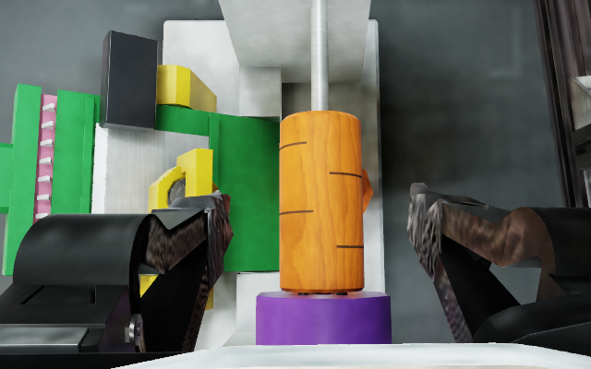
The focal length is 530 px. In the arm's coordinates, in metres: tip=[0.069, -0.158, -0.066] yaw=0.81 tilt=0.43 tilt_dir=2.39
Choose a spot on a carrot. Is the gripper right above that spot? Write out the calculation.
Carrot: at (312, 146)
Where the gripper would land: (319, 213)
Offset right in the image: about -0.002 m
Offset up in the image: about 0.020 m
Image right, in the arm's axes = (cos(yaw), sin(yaw)) = (cos(0.81), sin(0.81)) = (0.689, 0.724)
Image up, in the arm's axes = (-sin(yaw), cos(yaw)) = (-0.724, 0.689)
Move = offset right * image right + offset up * image up = -0.002 * (0.689, 0.724) + 0.020 * (-0.724, 0.689) = (-0.016, 0.012) m
New position = tip + move = (0.069, -0.158) + (-0.016, 0.012) = (0.053, -0.146) m
Distance to move = sqrt((-0.016)^2 + 0.012^2) = 0.02000 m
Lined up (within 0.02 m)? 0.02000 >= 0.02, so no
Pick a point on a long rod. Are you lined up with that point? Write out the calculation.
Long rod: at (317, 18)
Where the gripper would land: (319, 213)
Offset right in the image: about 0.000 m
Offset up in the image: about 0.067 m
Image right, in the arm's axes = (cos(yaw), sin(yaw)) = (cos(0.81), sin(0.81)) = (0.689, 0.724)
Image up, in the arm's axes = (-sin(yaw), cos(yaw)) = (-0.724, 0.689)
Move = offset right * image right + offset up * image up = 0.000 * (0.689, 0.724) + 0.067 * (-0.724, 0.689) = (-0.049, 0.046) m
New position = tip + move = (0.069, -0.158) + (-0.049, 0.046) = (0.020, -0.112) m
Distance to move = sqrt((-0.049)^2 + 0.046^2) = 0.067 m
Lined up (within 0.02 m)? 0.067 >= 0.02, so no
